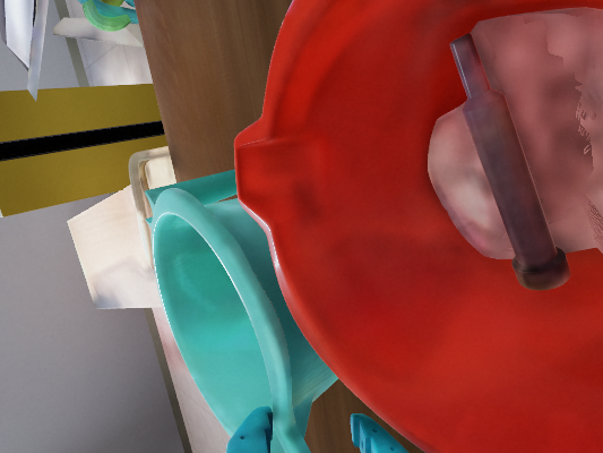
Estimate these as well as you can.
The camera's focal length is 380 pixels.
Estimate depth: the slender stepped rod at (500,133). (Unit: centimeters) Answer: Close to 11.4 cm.
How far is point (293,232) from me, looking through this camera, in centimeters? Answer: 12.6 cm or so.
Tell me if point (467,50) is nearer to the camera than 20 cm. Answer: Yes
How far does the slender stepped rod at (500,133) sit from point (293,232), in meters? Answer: Around 0.069 m.
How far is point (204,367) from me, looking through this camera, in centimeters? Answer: It's 22.2 cm away.
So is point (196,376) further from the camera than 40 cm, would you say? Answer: No
